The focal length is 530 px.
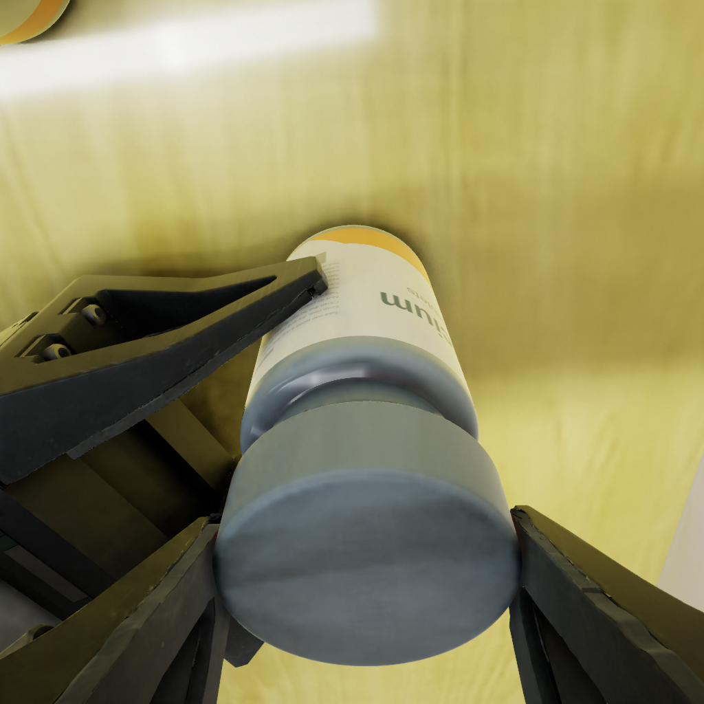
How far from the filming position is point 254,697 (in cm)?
30.9

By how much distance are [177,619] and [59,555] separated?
7.2 centimetres

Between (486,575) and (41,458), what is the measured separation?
9.1cm

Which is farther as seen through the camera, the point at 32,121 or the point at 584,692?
the point at 32,121

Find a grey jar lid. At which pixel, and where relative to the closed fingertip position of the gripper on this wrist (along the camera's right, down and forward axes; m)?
[395, 498], offset (0.004, -0.014, -0.022)

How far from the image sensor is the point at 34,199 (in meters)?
0.160

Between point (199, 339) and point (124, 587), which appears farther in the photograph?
point (199, 339)

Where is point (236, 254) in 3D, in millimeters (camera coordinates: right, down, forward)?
(-37, -31, 170)

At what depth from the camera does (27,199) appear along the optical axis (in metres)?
0.160

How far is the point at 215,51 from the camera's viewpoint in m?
0.141

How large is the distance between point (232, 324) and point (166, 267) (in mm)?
70

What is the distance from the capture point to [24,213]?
0.162 meters

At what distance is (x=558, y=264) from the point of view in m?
0.173

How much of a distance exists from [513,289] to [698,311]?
66 mm

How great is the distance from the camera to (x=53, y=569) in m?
0.124

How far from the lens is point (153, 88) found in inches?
5.71

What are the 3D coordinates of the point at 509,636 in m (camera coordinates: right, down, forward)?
(0.084, 0.151, 0.281)

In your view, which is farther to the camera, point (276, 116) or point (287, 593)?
point (276, 116)
